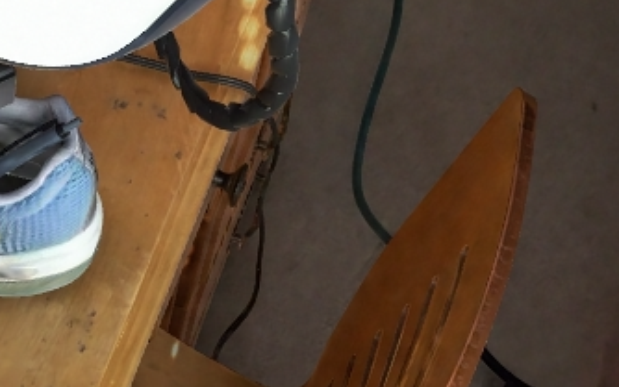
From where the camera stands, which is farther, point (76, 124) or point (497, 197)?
point (497, 197)

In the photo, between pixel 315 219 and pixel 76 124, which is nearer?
pixel 76 124

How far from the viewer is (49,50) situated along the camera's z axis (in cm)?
55.5

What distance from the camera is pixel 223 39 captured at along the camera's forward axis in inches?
45.28

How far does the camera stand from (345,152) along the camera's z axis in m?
2.024

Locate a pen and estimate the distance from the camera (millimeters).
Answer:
(39,145), 963 millimeters

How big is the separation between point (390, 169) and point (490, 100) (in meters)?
0.163

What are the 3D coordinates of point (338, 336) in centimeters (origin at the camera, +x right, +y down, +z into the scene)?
(2.1, 10.2, 130.4)

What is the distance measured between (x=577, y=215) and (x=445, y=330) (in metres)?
1.012

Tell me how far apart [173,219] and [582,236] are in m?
1.020

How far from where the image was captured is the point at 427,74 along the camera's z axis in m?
2.105

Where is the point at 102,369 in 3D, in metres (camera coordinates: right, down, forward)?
(-0.115, 0.098, 1.008)

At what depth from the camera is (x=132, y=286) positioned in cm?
104.0

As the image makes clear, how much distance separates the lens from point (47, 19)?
53.9cm

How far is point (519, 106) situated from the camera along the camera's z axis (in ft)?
3.652

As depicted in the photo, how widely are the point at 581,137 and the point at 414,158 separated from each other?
20.4cm

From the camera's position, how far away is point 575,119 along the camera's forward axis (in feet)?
6.914
